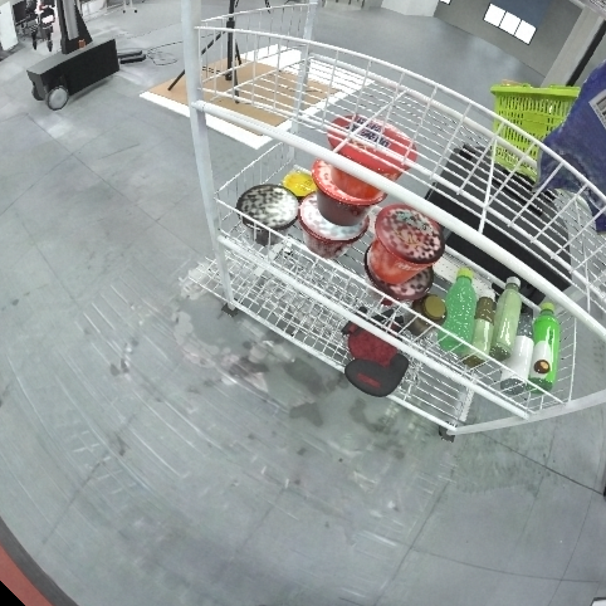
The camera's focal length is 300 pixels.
estimated depth of the spot at pixel (321, 568)	22.6 in
estimated 3D distance, the noodle bowl at (327, 204) to the spot at pixel (465, 175)	28.6 in
the noodle bowl at (327, 204) distance from viewpoint	16.8 in
the spot at pixel (553, 91) depth (from camera)	12.0 in
camera range to the spot at pixel (135, 282)	33.9 in
depth order the spot at pixel (77, 253) vs the spot at pixel (15, 372) - farther	the spot at pixel (77, 253)
range the spot at pixel (174, 350) to the spot at pixel (321, 568)	27.9 in
the spot at pixel (174, 350) depth from viewpoint	31.1 in
